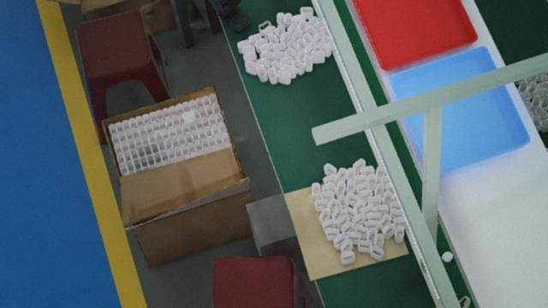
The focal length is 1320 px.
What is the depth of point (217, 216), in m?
5.187
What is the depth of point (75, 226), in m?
5.507
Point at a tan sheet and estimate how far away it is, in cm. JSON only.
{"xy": [320, 256], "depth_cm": 452.4}
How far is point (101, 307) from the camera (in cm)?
532.4
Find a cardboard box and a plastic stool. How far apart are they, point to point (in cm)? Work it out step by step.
Cardboard box: pixel (158, 208), depth ≈ 508.1 cm
Plastic stool: pixel (106, 40), depth ≈ 537.8 cm
Gap in the image plane ≈ 71.1 cm
Depth gap = 537.8 - 508.1 = 29.7 cm
Straight-line distance = √(gap in the image plane² + depth gap²) = √(71.1² + 29.7²) = 77.1 cm
